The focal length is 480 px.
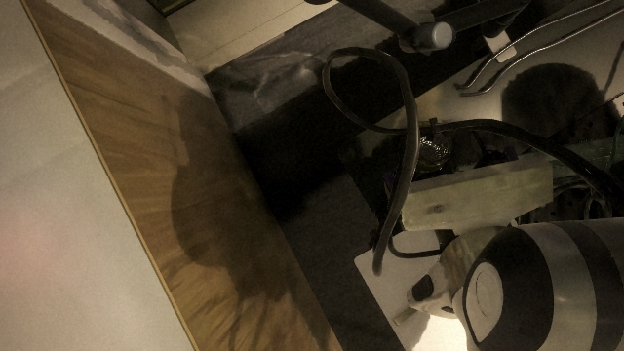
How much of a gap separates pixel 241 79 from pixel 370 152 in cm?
86.4

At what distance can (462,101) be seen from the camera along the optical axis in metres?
0.651

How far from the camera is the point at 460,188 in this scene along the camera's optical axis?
1.370 ft

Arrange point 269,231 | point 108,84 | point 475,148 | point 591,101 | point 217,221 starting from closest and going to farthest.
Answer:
point 475,148, point 591,101, point 108,84, point 217,221, point 269,231

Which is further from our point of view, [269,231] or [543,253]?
[269,231]

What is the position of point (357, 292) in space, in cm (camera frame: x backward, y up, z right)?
(-140.3, -34.5, 13.3)

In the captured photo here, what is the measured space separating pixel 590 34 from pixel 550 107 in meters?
0.110

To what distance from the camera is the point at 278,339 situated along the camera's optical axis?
858 mm

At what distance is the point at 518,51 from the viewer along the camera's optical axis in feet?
2.119

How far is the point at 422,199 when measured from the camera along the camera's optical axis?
16.58 inches

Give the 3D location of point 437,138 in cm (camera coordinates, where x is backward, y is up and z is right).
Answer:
(-59.6, 4.6, 15.6)

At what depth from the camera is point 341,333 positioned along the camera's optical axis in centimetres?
140.5

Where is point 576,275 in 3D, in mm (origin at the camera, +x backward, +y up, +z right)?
(-302, -63, 167)

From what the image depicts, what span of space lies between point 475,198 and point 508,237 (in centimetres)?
8.9

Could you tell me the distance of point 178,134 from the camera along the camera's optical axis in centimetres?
90.3

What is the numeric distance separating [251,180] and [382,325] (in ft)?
1.867

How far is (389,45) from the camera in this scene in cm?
140.1

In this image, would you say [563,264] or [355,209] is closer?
[563,264]

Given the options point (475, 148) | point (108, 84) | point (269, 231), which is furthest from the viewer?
point (269, 231)

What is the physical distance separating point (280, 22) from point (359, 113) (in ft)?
1.176

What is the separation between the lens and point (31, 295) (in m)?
0.345

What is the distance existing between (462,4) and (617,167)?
3.078 feet

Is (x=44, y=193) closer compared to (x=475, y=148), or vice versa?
(x=44, y=193)
